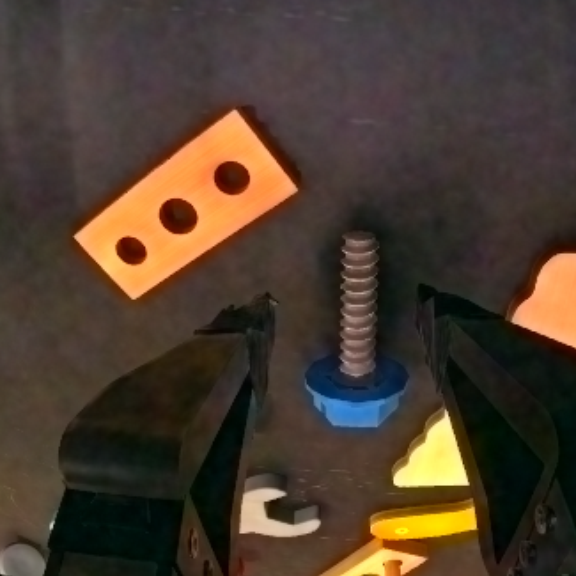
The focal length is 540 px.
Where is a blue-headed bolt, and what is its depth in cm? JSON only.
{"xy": [351, 389], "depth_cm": 16.3}
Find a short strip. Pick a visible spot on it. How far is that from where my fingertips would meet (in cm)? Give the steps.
Where the fingertips would meet: pixel (346, 301), depth: about 14.7 cm
Short strip: pixel (144, 195), depth: about 15.4 cm
Ahead = object depth - fingertip depth = 15.4 - 14.7 = 0.7 cm
Right of the fingertips: about -6.0 cm
Down from the fingertips: about -3.0 cm
Distance = sqrt(ahead^2 + right^2 + down^2) = sqrt(0.7^2 + (-6.0)^2 + (-3.0)^2) = 6.7 cm
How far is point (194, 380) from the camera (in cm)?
9.0
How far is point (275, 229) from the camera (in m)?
0.165
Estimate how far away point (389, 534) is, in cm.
23.7
